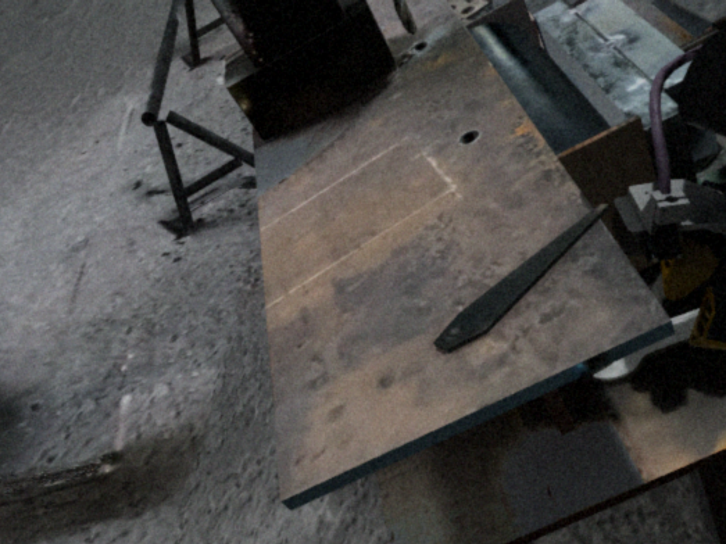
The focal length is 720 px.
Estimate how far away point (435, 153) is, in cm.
59.9
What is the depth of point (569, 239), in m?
0.46
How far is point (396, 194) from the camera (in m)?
0.58
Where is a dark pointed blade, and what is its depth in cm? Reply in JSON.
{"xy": [451, 339], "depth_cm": 44.9}
